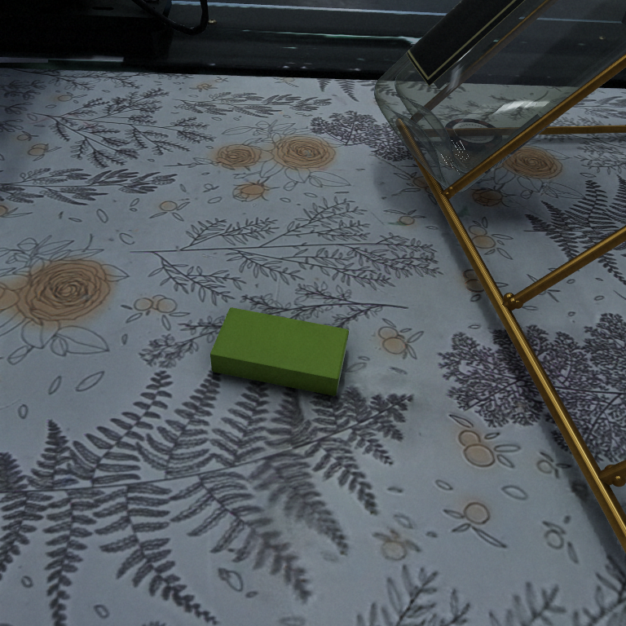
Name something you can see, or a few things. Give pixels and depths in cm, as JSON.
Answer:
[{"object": "green block", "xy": [314, 371], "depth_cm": 22.6}, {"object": "gold wire rack", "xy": [514, 331], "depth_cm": 24.4}]

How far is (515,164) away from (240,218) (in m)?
0.185

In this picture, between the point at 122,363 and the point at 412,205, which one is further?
the point at 412,205

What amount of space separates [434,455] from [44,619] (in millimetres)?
140

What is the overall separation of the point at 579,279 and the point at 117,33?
1.237 feet

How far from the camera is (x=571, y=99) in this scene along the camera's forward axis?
27.9 centimetres

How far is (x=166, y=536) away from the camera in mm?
190

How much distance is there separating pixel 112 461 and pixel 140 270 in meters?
0.104

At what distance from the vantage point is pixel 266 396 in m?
0.232

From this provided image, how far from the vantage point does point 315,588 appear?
182mm

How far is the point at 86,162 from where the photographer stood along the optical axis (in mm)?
341

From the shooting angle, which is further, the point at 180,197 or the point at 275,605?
the point at 180,197

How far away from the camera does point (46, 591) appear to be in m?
0.176

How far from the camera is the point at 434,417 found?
22.9 centimetres

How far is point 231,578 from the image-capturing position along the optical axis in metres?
0.182

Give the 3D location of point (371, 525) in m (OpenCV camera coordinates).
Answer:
(0.020, 0.073, 0.197)

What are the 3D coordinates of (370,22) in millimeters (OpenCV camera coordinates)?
(52, -262, 515)

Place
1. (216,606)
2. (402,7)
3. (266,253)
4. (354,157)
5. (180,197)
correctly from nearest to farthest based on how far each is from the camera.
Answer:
1. (216,606)
2. (266,253)
3. (180,197)
4. (354,157)
5. (402,7)
